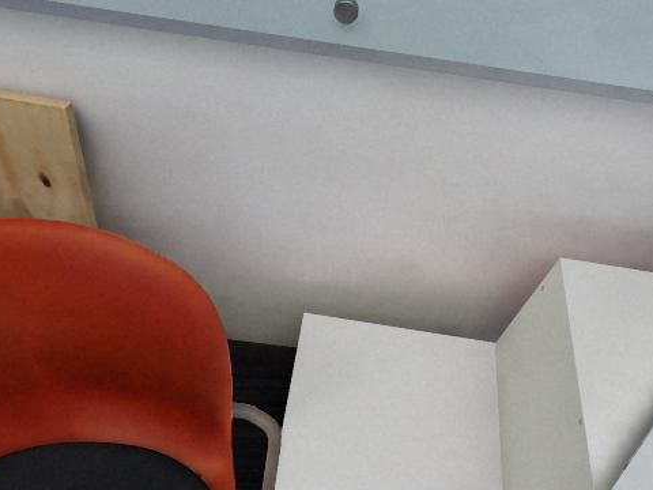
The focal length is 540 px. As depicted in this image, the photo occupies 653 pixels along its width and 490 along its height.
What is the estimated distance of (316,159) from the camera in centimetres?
74.5

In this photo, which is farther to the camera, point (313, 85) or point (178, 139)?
point (178, 139)

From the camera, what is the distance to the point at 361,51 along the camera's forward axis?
0.590 m

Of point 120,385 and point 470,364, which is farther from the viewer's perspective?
point 470,364

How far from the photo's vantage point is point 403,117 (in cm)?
67.0

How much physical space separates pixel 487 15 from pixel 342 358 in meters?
0.556

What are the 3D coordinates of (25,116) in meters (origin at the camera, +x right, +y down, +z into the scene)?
(-0.377, -0.161, 0.704)

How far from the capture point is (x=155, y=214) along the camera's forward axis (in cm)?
88.3

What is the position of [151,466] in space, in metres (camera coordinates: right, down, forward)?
(-0.235, 0.298, 0.747)

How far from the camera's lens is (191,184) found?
0.815 metres

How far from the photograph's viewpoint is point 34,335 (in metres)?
0.636

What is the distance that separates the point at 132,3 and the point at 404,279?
60.1cm

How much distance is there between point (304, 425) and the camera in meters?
0.809

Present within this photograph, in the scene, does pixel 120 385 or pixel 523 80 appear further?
pixel 120 385

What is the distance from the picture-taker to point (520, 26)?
525mm

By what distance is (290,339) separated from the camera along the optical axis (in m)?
1.189

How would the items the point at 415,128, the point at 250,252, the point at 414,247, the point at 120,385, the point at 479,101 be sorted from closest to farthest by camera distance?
the point at 479,101 → the point at 415,128 → the point at 120,385 → the point at 414,247 → the point at 250,252

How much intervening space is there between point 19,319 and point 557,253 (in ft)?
2.446

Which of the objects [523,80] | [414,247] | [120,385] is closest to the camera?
[523,80]

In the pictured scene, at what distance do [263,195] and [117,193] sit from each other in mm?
228

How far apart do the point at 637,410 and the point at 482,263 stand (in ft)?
1.154

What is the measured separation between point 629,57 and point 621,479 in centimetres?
41.8

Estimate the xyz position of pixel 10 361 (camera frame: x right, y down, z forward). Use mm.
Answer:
(-373, 138, 666)
